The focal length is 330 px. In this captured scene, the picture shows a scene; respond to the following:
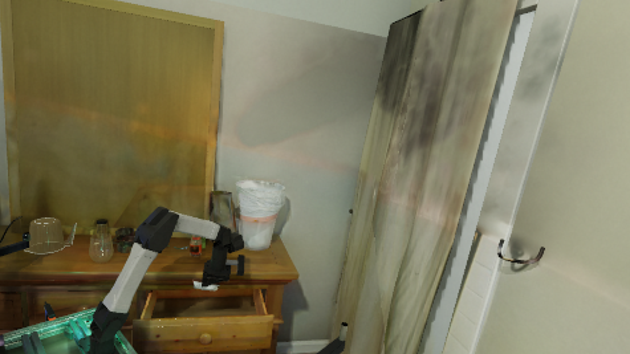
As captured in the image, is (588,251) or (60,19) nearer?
(588,251)

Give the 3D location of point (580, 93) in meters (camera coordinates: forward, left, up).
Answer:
(1.010, -0.752, 0.232)

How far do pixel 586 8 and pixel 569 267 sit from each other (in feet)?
2.424

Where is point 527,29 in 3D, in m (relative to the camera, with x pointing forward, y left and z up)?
(1.231, -0.728, 0.503)

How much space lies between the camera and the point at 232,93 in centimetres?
171.8

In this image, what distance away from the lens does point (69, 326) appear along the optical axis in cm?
99.4

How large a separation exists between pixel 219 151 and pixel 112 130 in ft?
1.673

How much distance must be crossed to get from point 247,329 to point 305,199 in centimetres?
86.6

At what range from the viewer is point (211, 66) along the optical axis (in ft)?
5.279

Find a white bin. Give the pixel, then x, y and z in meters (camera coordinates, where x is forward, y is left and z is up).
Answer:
(259, 196), at (1.534, 0.270, -0.100)

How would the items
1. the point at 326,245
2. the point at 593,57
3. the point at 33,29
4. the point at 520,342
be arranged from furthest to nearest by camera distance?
the point at 326,245 → the point at 33,29 → the point at 520,342 → the point at 593,57

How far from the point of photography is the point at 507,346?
1116mm

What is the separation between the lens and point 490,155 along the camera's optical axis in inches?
51.74

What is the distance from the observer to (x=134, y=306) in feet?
4.326

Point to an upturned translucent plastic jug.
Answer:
(45, 232)

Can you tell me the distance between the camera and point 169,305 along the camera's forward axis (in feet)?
4.837

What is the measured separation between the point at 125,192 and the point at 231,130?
24.17 inches

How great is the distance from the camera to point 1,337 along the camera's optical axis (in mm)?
922

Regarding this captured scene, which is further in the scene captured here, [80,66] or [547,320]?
[80,66]
